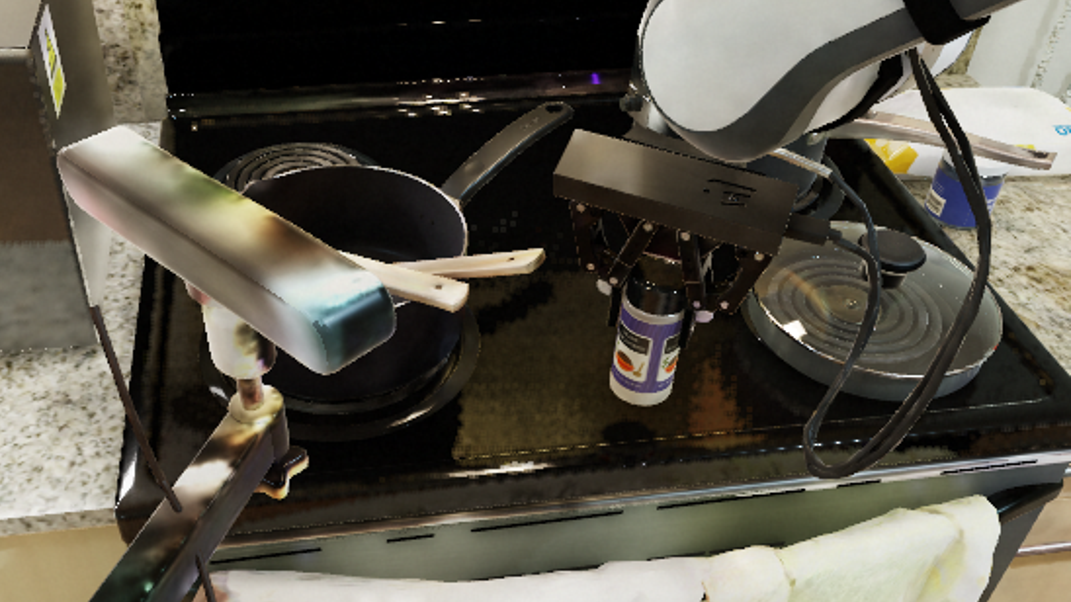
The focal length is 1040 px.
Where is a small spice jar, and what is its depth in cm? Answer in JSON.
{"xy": [647, 364], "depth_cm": 75.6}
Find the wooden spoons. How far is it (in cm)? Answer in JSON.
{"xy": [534, 260], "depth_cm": 71.6}
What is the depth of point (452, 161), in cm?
110.2
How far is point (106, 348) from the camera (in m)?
0.388
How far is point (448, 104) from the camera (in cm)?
118.3
